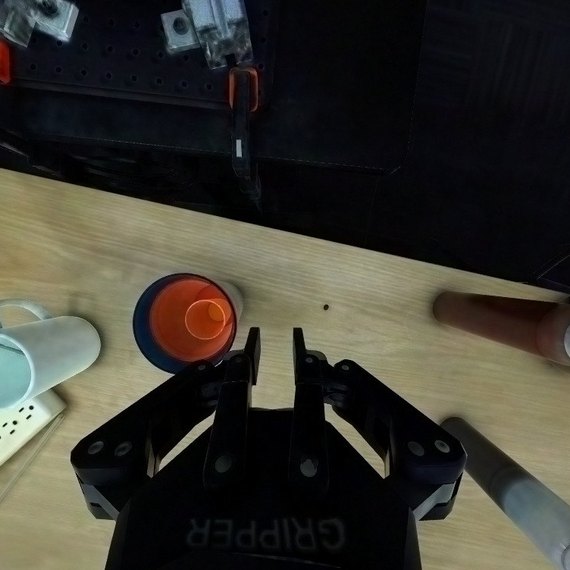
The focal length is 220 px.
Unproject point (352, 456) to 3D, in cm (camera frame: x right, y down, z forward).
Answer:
(2.2, 5.8, 7.6)

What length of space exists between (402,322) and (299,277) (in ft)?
0.510

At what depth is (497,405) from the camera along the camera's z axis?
1.064ft

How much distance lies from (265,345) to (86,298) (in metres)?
0.249

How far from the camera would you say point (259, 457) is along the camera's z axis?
0.246ft

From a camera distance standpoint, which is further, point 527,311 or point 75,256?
point 75,256

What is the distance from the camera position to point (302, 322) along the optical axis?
309 millimetres

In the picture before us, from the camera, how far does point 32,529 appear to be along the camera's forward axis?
31.7 centimetres

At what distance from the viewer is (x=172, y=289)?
0.209 m

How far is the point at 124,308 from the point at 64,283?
85mm

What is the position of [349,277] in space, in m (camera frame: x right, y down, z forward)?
(0.087, -0.010, 0.306)

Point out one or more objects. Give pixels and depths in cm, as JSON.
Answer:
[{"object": "clear straw", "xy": [39, 445], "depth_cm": 30.2}, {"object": "blue cup", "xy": [142, 312], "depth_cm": 19.2}, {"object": "squeeze bottle", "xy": [552, 534], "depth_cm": 19.0}, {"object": "orange cup", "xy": [209, 317], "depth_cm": 27.7}]

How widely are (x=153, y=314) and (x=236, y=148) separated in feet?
0.555

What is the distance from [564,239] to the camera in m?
0.591

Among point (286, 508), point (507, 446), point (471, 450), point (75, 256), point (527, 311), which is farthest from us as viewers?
point (507, 446)

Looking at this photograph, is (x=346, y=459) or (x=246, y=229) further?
(x=246, y=229)

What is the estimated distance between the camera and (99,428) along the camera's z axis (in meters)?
0.082

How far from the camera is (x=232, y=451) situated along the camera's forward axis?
70 millimetres
